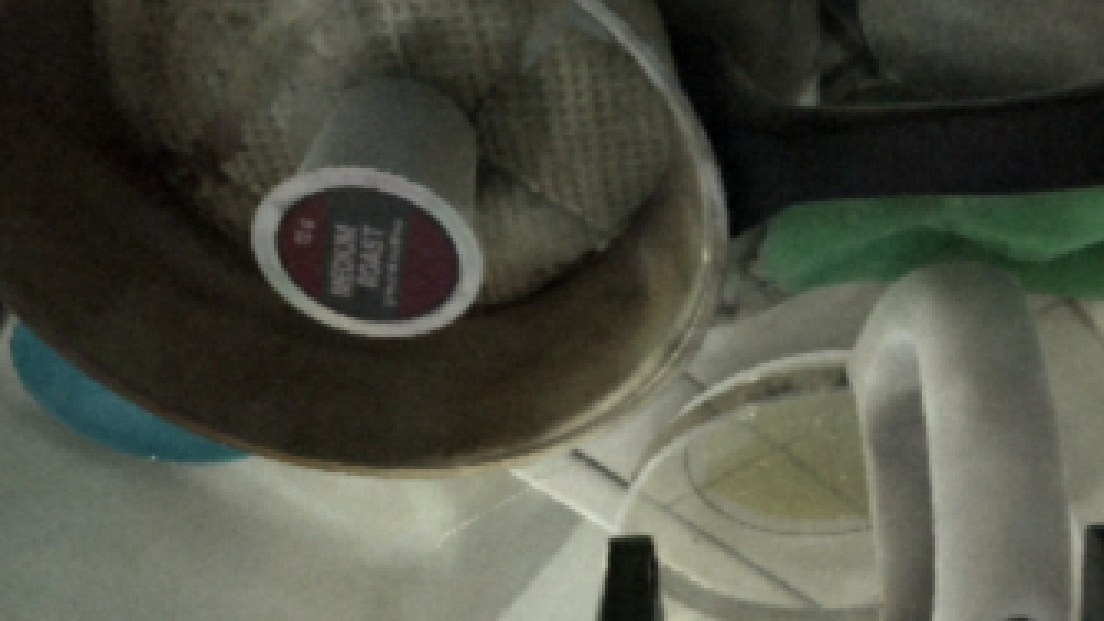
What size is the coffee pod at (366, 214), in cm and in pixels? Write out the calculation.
Actual size ≈ 5.9 cm
Opposite edges: (366, 83), (366, 336)
Size in pixels = 336 - 83 = 253 px
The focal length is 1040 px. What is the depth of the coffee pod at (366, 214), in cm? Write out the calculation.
Depth = focal length · actual size / size in pixels = 1040 · 5.9 / 253 = 24.3 cm
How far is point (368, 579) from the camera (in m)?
0.74
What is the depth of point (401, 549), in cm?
75.7
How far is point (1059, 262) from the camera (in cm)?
29.2
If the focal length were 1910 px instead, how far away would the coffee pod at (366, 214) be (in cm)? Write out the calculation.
Depth = focal length · actual size / size in pixels = 1910 · 5.9 / 253 = 44.5 cm
